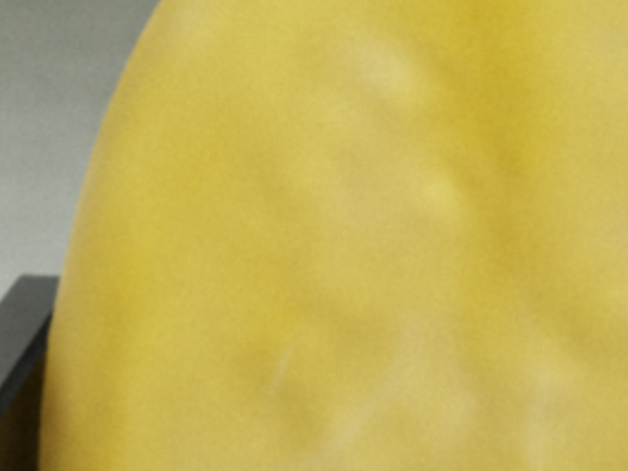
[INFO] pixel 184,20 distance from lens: 0.133m
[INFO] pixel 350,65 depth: 0.127m
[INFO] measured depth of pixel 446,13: 0.131m
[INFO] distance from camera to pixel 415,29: 0.129m
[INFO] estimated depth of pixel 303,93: 0.125m
